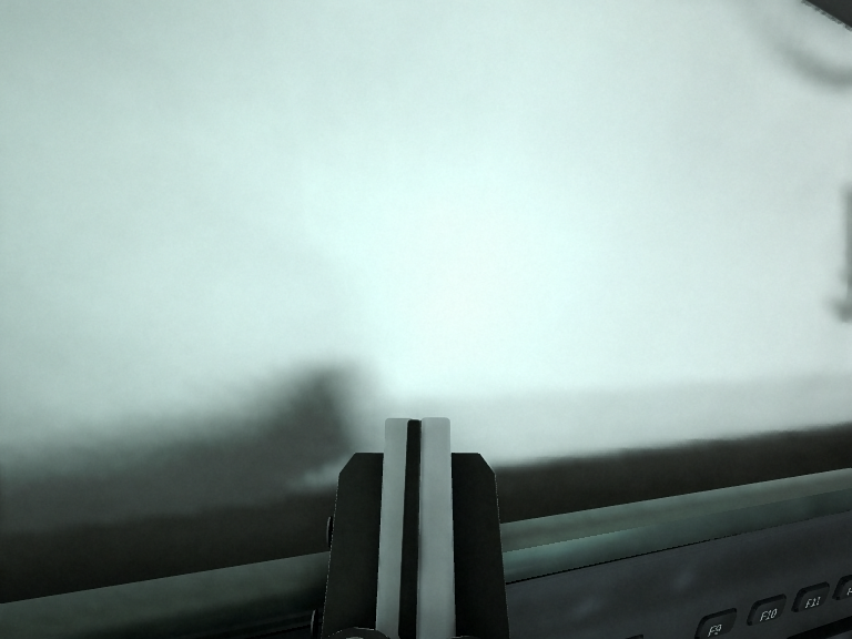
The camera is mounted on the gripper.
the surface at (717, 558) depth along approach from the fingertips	1.3 cm
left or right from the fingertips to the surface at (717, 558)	Right
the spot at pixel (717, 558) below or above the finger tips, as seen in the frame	Below
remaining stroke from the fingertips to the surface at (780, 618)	1.9 cm
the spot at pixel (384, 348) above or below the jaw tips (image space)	Above
